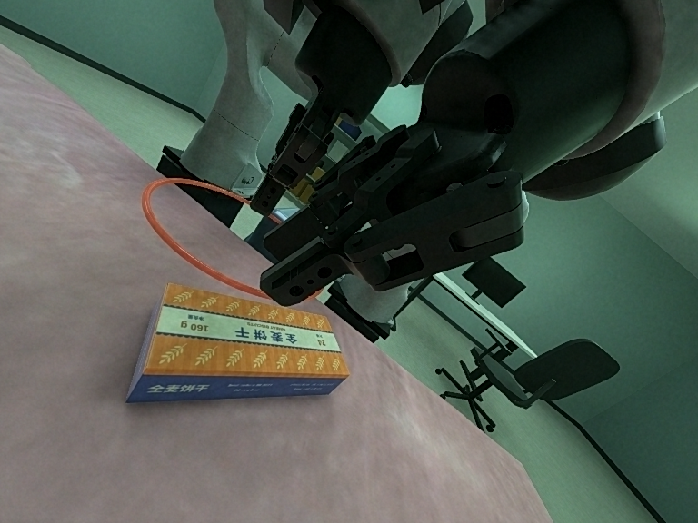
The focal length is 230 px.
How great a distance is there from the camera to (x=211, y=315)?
219mm

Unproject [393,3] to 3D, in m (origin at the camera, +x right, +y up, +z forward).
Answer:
(0.031, 0.175, 0.156)

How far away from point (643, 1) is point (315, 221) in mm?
150

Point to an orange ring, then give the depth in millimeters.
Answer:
(184, 255), 121 millimeters

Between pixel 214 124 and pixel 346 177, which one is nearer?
pixel 346 177

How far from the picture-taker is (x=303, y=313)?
31.4cm

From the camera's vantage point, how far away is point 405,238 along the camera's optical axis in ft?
0.25

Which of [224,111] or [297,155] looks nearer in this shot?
[297,155]

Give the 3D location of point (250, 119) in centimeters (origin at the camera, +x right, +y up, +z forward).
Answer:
(-21.6, 31.2, 50.3)

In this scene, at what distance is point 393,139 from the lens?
121 mm

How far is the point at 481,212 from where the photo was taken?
69 mm

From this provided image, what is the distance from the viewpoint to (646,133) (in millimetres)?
172

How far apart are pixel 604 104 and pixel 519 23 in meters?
0.05

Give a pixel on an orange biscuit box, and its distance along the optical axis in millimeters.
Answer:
(234,363), 197 millimeters

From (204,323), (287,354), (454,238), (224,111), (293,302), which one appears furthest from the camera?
(224,111)

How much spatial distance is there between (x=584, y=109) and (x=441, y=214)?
0.261ft

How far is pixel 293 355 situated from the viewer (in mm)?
245

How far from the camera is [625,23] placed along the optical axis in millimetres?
82

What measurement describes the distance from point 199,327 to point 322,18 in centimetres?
26.6
